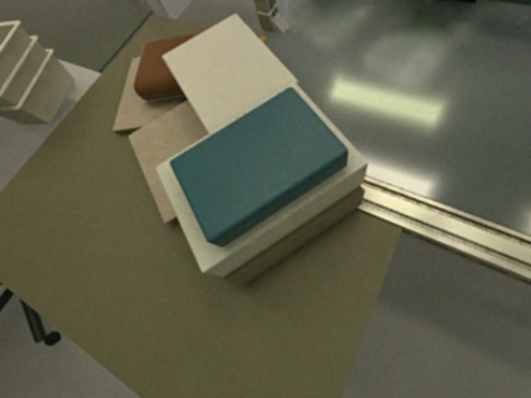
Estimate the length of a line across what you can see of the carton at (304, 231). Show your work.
Physical size ~ 21.4 cm
Opposite edges: (228, 283), (365, 192)
Apparent size = sqrt((365 - 228)**2 + (283 - 192)**2) = 164 px
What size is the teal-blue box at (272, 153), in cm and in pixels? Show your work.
Physical size ~ 16.5 cm
Opposite edges: (191, 207), (322, 121)
Apparent size = sqrt((322 - 191)**2 + (207 - 121)**2) = 157 px
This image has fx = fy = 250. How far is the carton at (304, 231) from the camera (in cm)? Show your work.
Depth = focal length * physical size / apparent size = 250 * 21.4 / 164 = 32.6 cm
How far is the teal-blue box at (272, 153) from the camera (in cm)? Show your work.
Depth = focal length * physical size / apparent size = 250 * 16.5 / 157 = 26.3 cm
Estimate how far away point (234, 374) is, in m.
0.326
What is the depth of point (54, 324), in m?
0.388
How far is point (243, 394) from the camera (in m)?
0.317
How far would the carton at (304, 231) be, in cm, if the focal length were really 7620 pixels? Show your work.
Depth = focal length * physical size / apparent size = 7620 * 21.4 / 164 = 994.3 cm
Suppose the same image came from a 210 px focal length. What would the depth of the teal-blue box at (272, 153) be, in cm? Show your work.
Depth = focal length * physical size / apparent size = 210 * 16.5 / 157 = 22.1 cm
